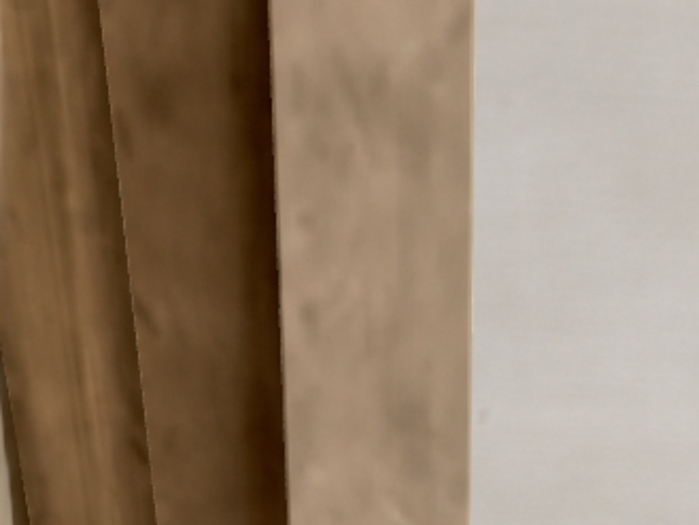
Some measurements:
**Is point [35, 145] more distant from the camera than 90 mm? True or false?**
True

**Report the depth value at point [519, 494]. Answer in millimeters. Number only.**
1631

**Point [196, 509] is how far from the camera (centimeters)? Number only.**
18.2

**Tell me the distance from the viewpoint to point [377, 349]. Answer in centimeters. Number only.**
14.7

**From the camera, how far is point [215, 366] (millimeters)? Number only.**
172

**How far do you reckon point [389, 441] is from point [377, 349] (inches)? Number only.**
0.4

